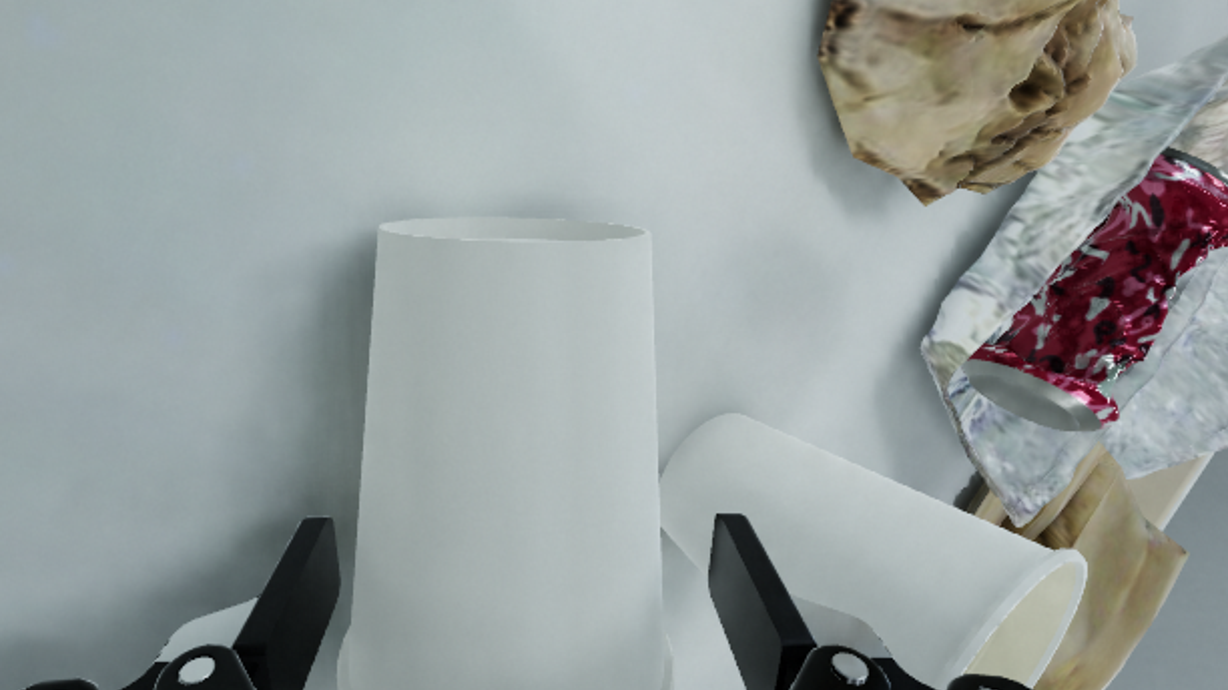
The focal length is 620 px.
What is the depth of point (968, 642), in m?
0.139
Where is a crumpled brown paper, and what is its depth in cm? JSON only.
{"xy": [911, 63], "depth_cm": 17.2}
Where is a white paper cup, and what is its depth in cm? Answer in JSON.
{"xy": [504, 500], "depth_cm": 10.8}
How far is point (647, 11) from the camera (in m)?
0.157
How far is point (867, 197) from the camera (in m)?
0.231
